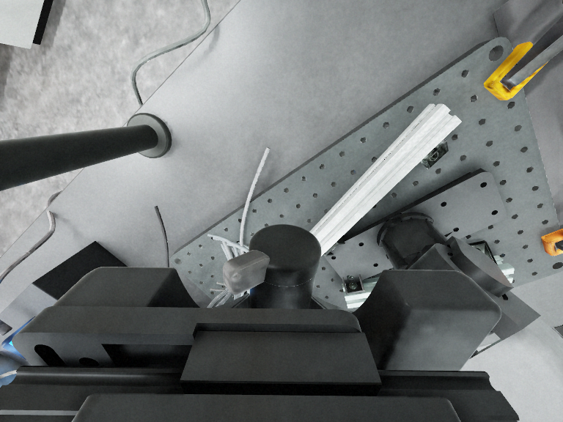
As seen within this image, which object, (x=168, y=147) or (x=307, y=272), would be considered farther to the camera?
(x=168, y=147)

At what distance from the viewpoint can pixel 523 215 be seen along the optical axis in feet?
0.836

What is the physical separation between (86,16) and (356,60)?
1474mm

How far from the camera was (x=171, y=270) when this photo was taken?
5.0 cm

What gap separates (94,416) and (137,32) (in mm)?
1473

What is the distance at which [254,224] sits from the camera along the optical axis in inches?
11.44

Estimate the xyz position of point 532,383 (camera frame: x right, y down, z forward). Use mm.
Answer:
(129, 89, 112)

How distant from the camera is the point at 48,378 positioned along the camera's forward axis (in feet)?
0.120

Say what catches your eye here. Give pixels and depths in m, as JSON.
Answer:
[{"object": "black cylinder", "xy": [276, 263], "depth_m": 0.106}]

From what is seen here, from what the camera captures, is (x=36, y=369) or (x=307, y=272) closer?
(x=36, y=369)

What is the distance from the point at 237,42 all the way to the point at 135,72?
0.105 metres

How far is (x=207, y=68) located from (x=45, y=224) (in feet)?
1.168

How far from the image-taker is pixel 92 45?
1.067 meters

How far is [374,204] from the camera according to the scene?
23.7 cm

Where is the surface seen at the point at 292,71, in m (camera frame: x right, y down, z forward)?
(0.011, -0.144, 0.225)

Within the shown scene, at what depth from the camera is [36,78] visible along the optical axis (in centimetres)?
116.0

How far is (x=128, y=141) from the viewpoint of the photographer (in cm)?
21.2

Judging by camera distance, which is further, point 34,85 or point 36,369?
point 34,85
